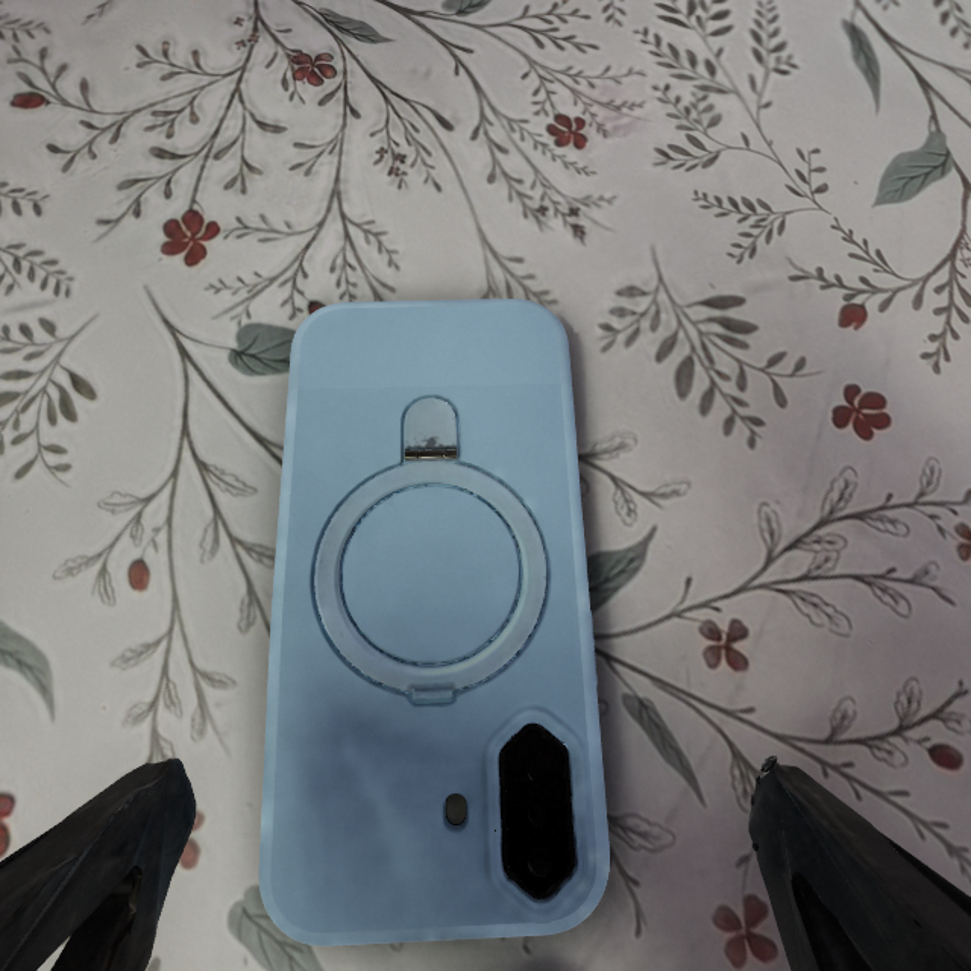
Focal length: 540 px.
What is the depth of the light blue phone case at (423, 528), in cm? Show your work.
Physical size ≈ 14.8 cm
Edges: (416, 300), (436, 940)
Size in the image = √((436 − 416)² + (940 − 300)²) = 640 px
Depth = focal length × physical size / size in the image = 540 × 14.8 / 640 = 12.5 cm
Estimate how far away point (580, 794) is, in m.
0.116
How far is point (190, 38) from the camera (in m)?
0.187
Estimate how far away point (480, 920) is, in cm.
11.1
